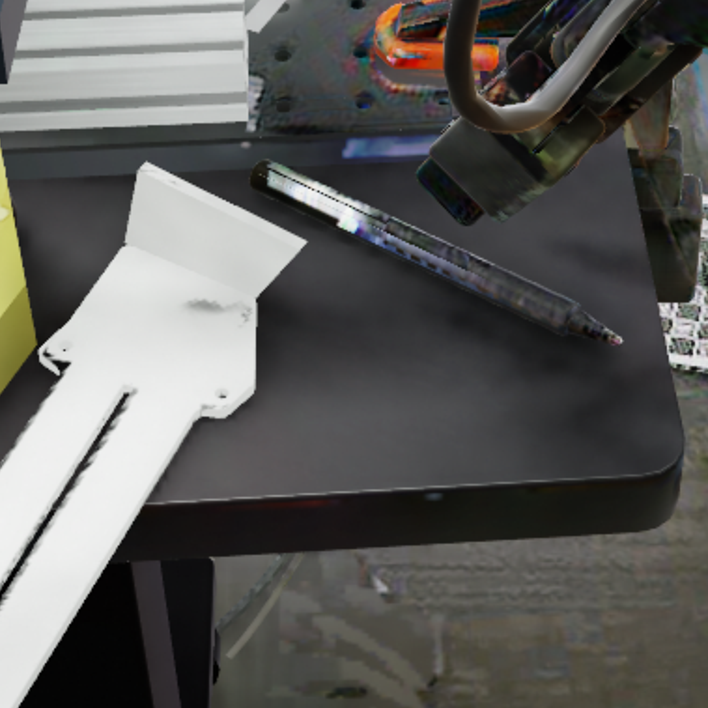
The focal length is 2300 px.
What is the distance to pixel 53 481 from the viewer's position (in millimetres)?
634

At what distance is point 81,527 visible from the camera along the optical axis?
2.043ft

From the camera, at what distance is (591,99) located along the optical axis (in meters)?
0.586

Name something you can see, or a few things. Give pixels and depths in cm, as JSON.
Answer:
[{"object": "pen", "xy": [580, 322], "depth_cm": 66.5}, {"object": "white bracket", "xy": [144, 325], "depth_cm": 67.4}]

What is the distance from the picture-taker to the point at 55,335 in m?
0.672

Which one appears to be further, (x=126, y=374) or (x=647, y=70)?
(x=126, y=374)

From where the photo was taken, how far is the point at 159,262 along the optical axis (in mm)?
692

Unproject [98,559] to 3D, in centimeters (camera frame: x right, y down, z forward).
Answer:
(-6.8, 5.5, 61.5)

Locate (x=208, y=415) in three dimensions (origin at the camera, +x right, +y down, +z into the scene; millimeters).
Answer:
(-41, 18, 654)

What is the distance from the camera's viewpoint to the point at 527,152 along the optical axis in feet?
1.770

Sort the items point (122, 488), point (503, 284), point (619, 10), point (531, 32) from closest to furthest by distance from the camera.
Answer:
point (619, 10)
point (531, 32)
point (122, 488)
point (503, 284)

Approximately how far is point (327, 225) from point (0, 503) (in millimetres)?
141

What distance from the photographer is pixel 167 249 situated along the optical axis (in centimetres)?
68.8

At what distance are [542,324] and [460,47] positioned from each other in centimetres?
28.0

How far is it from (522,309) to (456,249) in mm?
29

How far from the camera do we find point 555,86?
451mm

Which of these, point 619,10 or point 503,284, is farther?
point 503,284

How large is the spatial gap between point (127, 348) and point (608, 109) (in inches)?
6.57
